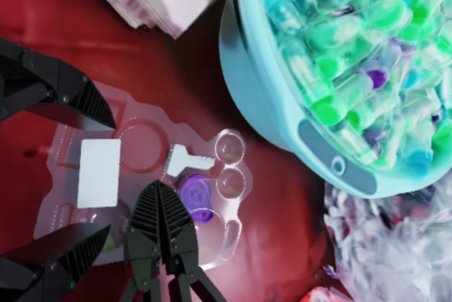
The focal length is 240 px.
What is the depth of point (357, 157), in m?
0.187
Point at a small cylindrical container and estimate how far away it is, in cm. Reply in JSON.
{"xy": [389, 57], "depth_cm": 18.4}
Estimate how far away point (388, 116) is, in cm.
18.6
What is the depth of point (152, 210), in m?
0.194
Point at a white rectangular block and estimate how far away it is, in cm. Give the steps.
Pixel: (92, 170)
Edges: (96, 207), (101, 139)
Span in the image = sqrt((101 - 96)^2 + (207 - 139)^2) = 68 px
Actual span: about 5.4 cm
Depth = focal length * actual span / span in the image = 240 * 5.4 / 68 = 19.1 cm
